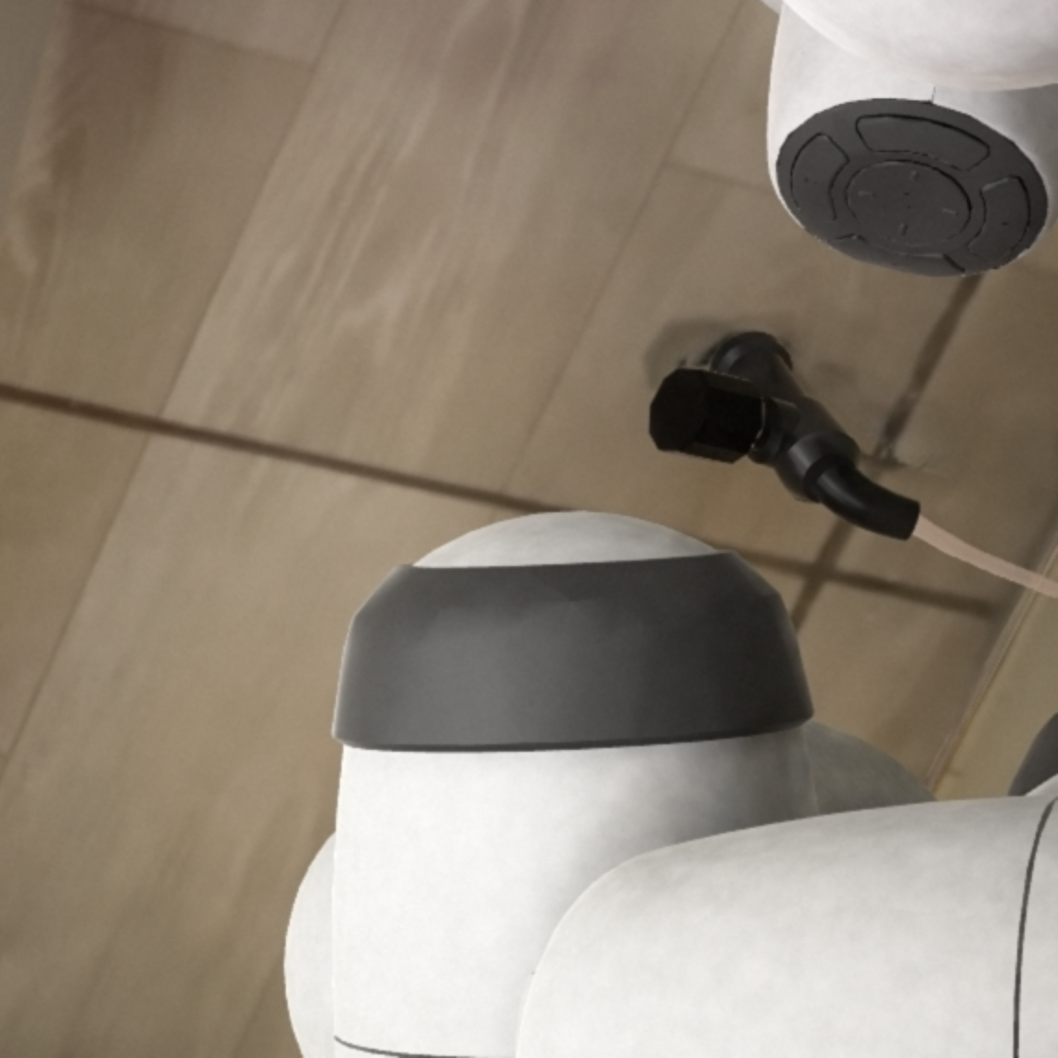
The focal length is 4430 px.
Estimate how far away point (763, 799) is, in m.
0.93
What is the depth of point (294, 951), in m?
1.05
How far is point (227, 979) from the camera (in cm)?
158.3
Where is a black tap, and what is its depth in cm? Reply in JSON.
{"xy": [810, 431], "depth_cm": 145.9}
